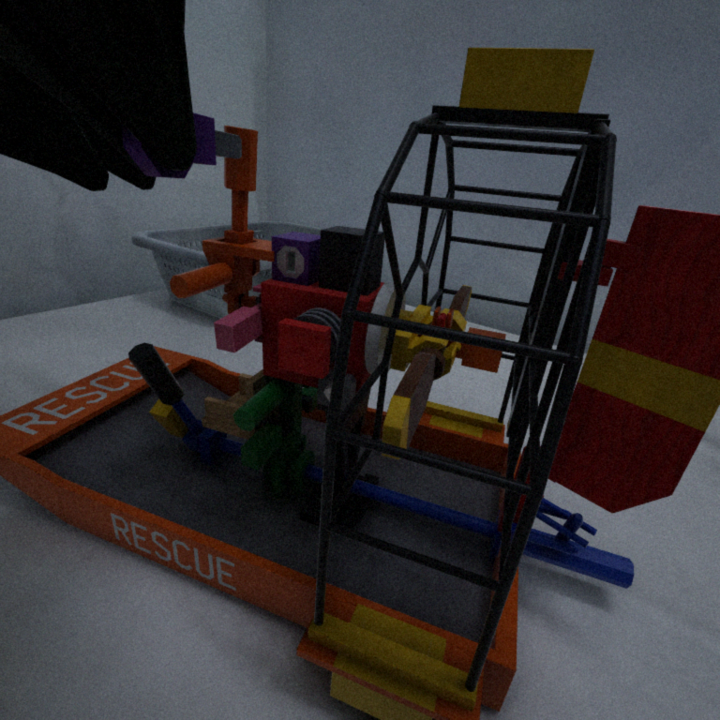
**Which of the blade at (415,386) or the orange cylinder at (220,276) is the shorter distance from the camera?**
The closer one is the blade.

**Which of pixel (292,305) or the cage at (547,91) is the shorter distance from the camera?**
The closer one is the cage at (547,91).

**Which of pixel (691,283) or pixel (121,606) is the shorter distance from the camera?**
The closer one is pixel (691,283).

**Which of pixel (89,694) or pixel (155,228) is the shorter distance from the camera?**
The closer one is pixel (89,694).

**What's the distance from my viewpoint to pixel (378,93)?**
About 79 centimetres from the camera.

